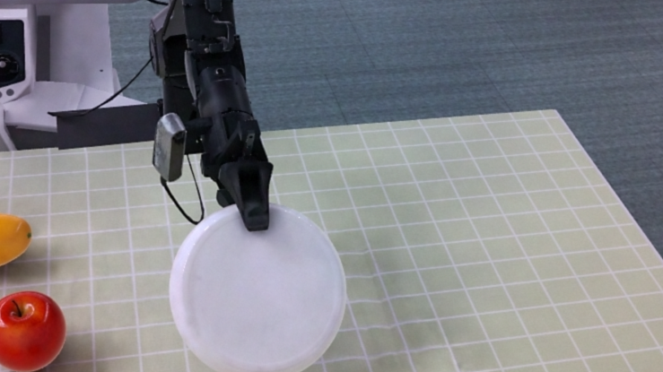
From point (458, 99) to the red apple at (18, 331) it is 1995 mm.
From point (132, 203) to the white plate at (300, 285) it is 318 mm.
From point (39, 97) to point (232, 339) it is 663 mm.
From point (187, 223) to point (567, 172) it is 525 mm.
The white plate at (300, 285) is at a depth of 924 mm.
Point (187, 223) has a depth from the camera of 1123 mm.
